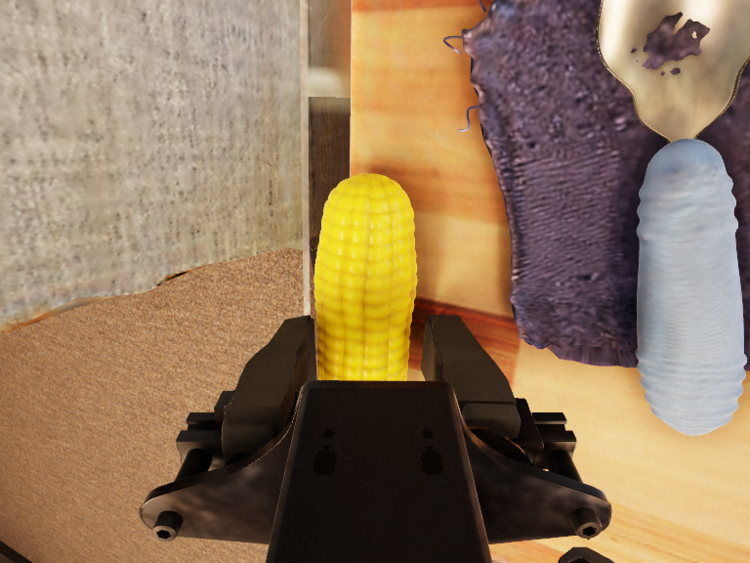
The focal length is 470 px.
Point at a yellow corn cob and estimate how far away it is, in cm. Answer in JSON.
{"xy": [368, 224], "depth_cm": 13.2}
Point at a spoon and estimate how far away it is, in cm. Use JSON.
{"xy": [678, 306], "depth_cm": 11.1}
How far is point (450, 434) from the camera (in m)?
0.07
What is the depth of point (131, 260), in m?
0.13
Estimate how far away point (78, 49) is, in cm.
11.1
